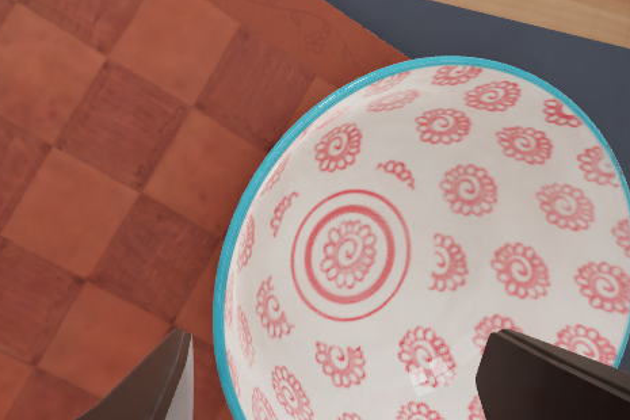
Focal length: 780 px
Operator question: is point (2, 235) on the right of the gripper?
Nope.
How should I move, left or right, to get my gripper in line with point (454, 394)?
Right.
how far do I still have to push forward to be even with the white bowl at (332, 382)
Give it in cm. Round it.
Around 7 cm.
